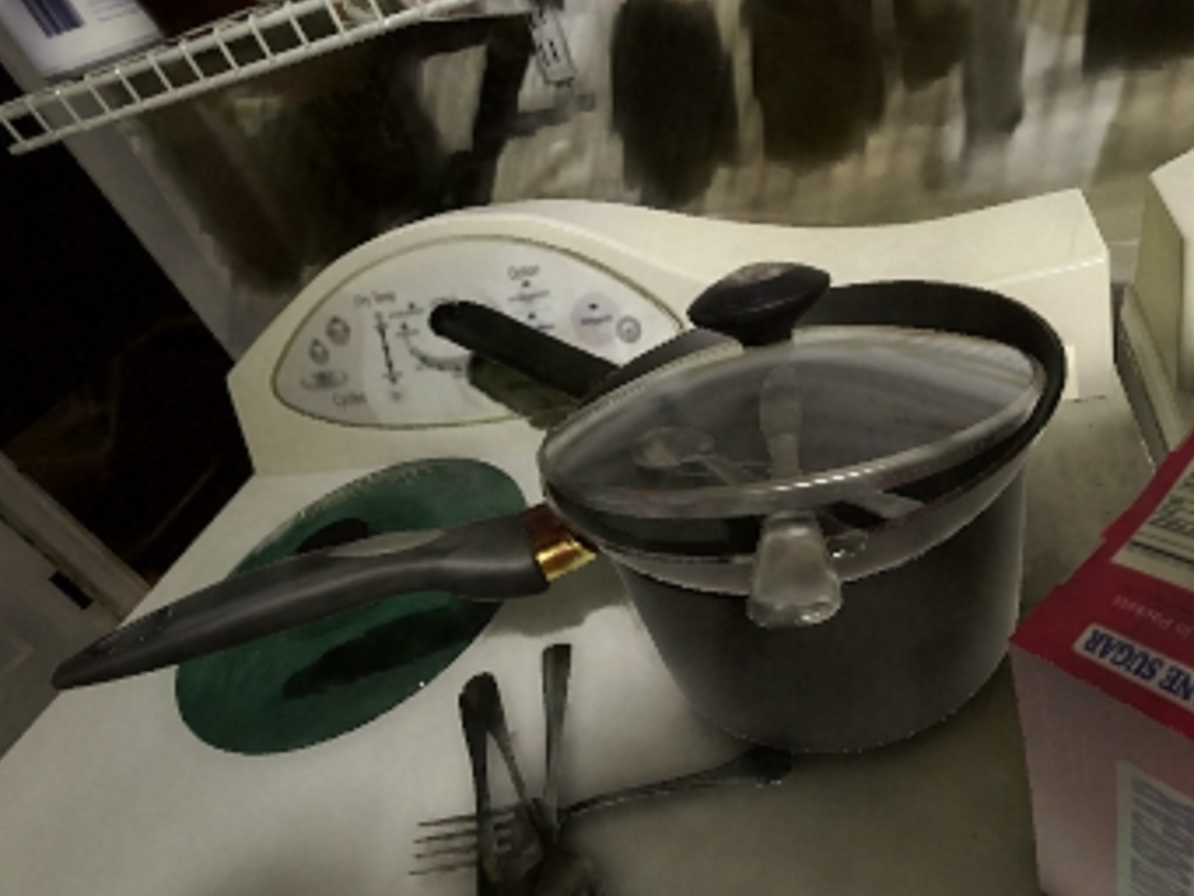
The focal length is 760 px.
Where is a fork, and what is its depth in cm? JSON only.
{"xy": [761, 757], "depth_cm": 33.5}
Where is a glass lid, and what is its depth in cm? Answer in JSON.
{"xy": [849, 393], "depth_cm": 23.6}
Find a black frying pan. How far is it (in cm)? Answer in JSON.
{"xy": [474, 547], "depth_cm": 26.1}
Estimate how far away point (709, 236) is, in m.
0.54
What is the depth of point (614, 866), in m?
0.32
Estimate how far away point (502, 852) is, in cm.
33.7
